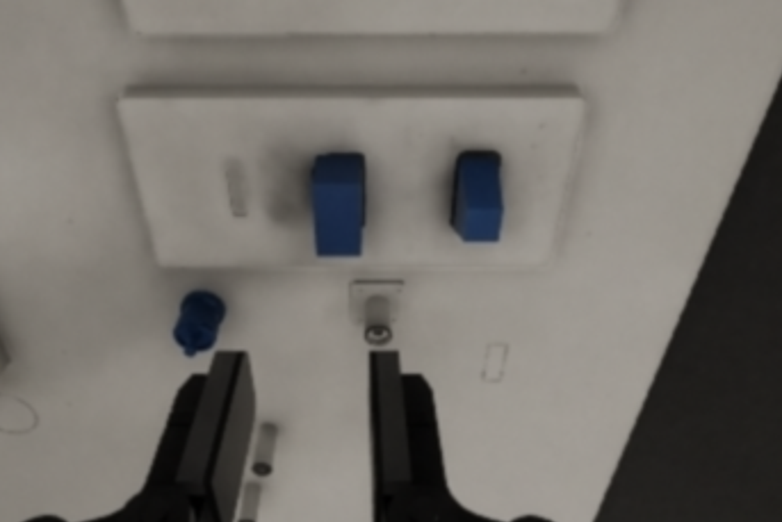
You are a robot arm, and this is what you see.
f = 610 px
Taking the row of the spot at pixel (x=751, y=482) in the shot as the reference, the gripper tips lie above it.
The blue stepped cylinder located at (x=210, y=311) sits 3 inches from the gripper's fingertips.
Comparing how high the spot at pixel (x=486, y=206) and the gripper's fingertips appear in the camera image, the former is higher.
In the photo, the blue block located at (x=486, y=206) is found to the right of the gripper.
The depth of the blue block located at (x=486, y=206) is 6 inches.
